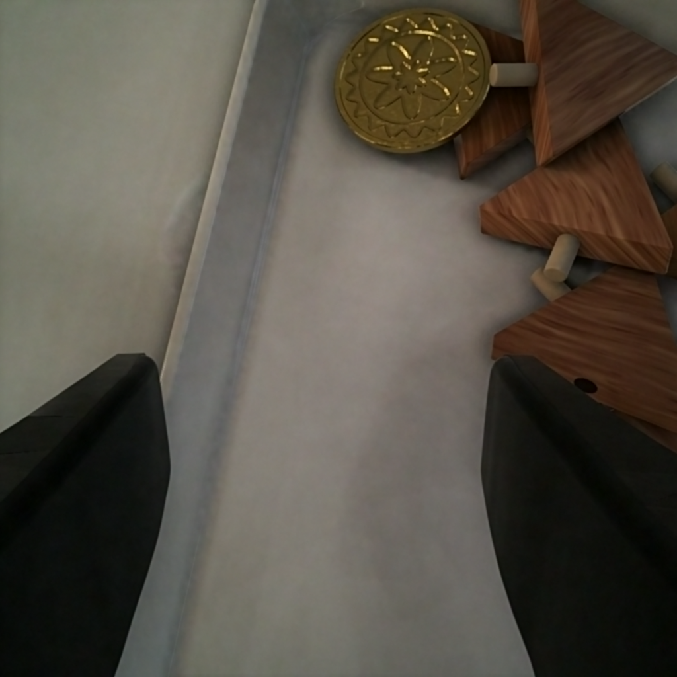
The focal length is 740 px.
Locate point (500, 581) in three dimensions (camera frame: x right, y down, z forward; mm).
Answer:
(35, 52, 159)

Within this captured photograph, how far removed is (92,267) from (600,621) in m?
0.15

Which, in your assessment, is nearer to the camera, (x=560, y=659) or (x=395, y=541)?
(x=560, y=659)

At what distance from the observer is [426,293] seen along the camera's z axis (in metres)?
0.18

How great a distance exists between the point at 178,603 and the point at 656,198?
0.486 ft

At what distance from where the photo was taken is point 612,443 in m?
0.07

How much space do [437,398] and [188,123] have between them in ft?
0.32

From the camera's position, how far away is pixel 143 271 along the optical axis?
182mm

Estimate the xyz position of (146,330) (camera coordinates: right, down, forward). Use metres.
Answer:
(-0.046, -0.002, 0.178)

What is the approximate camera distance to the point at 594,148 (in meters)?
0.18

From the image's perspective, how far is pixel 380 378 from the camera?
17.2 centimetres

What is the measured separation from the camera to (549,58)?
17.3cm

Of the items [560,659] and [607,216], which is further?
[607,216]

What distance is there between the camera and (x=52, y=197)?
0.614 ft

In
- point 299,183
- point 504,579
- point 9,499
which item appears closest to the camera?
point 9,499

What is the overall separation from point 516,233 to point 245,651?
112 millimetres

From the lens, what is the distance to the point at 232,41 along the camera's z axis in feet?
0.66

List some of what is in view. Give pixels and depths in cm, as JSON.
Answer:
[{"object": "wooden triangle", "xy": [580, 80], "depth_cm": 17.3}, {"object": "gold coin", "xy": [416, 93], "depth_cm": 18.2}]
